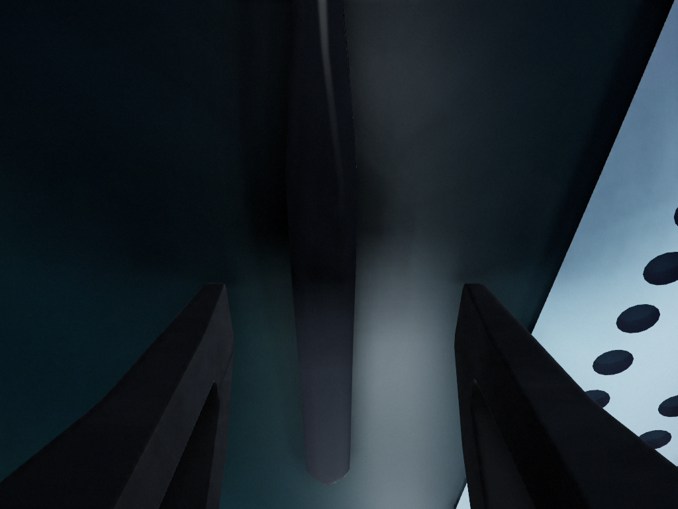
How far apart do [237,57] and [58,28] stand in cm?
2.3

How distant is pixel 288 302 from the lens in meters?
0.119

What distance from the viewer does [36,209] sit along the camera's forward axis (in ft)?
0.346

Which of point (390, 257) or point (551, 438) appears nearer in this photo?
point (551, 438)

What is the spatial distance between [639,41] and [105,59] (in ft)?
0.229

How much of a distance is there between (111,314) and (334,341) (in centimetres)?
4.0

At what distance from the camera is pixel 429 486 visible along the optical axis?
0.524 ft

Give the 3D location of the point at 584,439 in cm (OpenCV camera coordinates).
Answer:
(2.4, 1.8, 6.5)

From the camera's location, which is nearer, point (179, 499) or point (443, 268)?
point (179, 499)

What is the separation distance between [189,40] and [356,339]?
0.062 m

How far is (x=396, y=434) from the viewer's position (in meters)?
0.146

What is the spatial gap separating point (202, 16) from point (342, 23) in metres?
0.019

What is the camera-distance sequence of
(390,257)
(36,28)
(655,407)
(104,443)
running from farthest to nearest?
1. (655,407)
2. (390,257)
3. (36,28)
4. (104,443)

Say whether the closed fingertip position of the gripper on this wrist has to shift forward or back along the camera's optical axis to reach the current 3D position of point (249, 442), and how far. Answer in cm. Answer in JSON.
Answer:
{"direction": "forward", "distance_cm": 3.9}

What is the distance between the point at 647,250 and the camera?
0.357ft

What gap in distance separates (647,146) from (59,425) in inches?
4.83

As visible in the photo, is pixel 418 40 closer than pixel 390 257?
Yes

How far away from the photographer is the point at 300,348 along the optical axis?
118 mm

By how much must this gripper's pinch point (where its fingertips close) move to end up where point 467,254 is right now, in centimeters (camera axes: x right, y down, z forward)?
(2.0, -0.9, 0.5)

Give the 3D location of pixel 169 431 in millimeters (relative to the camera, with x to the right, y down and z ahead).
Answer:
(-18, 19, 73)

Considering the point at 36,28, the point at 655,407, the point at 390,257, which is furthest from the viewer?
the point at 655,407

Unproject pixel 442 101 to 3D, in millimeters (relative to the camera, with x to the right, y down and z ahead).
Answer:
(14, -21, 94)

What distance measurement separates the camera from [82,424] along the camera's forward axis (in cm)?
6.8

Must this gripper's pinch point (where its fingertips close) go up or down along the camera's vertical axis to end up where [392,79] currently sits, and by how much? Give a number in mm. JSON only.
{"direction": "up", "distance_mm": 32}

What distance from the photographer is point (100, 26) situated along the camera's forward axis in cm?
8.7

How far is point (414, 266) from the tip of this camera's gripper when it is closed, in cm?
1.5

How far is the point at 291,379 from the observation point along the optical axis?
5.24 inches
